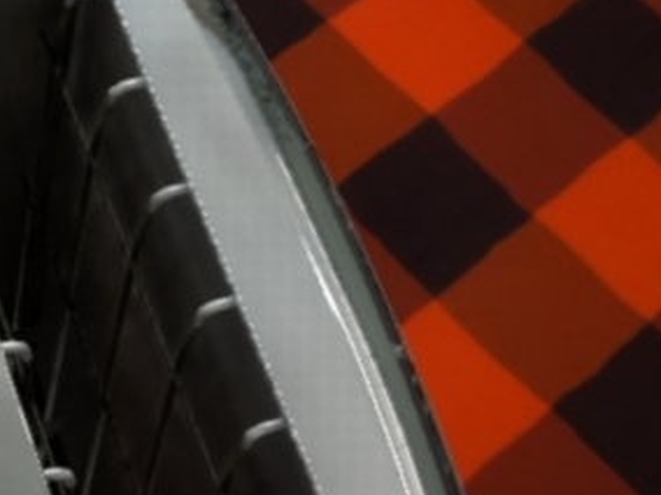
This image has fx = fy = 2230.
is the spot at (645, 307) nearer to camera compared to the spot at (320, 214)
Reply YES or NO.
NO
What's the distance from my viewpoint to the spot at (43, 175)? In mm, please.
411 mm
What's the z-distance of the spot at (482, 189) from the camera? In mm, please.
593 mm
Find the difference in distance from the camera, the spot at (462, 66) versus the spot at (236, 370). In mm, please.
280 mm
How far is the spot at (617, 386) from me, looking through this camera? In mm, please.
563 mm
